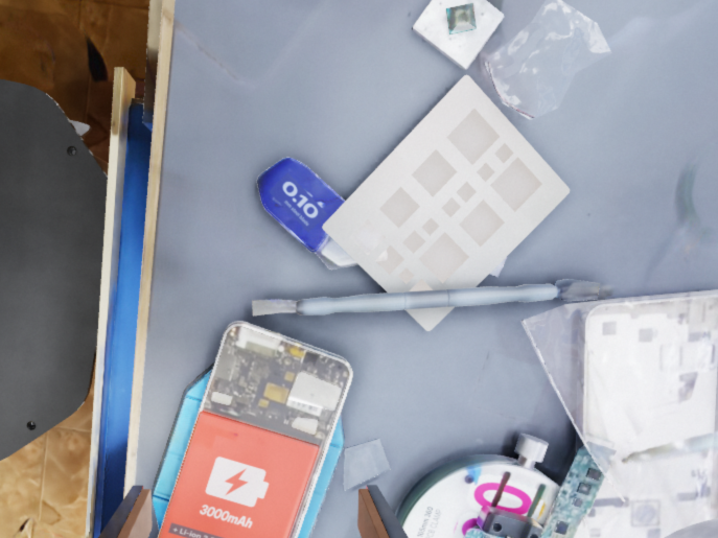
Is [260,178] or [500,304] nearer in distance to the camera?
[260,178]

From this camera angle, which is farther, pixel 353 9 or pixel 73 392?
pixel 73 392

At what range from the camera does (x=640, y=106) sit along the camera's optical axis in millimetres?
298

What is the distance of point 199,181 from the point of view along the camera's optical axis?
25.5 centimetres

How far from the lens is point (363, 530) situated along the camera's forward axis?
0.16 meters

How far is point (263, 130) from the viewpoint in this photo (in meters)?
0.26

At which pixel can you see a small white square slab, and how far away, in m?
[440,38], 0.274 m

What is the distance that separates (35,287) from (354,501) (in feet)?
1.80

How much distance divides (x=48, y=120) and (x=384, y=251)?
1.834 ft

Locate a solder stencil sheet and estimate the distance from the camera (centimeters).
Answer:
(406, 234), 27.1 centimeters

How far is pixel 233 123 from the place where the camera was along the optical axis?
0.845ft

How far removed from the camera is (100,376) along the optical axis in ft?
1.03

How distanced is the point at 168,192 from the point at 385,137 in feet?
0.38

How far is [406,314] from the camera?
0.28 metres

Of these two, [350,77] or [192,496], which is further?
[350,77]

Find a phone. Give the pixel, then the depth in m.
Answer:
(257, 412), 0.249 m

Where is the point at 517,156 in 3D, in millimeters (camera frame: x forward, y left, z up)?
(282, -76, 56)

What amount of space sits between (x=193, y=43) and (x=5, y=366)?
57.8 centimetres

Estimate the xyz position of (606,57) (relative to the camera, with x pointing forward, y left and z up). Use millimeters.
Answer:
(294, -119, 104)

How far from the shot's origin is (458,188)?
0.901ft
